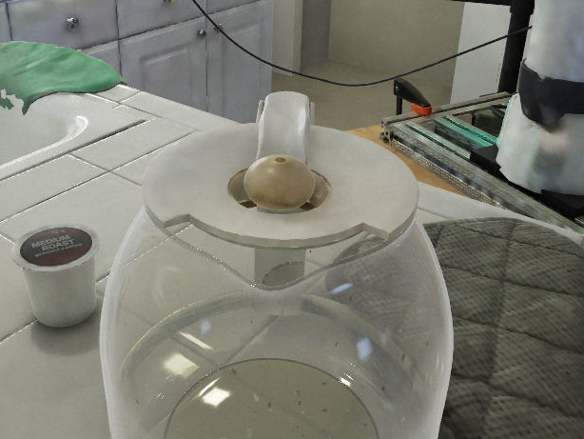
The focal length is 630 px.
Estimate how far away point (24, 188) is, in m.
0.519
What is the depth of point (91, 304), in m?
0.378
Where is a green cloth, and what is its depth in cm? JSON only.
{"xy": [13, 65], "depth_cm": 77.7}
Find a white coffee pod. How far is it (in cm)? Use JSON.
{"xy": [61, 279], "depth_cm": 35.3}
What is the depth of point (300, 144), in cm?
26.9
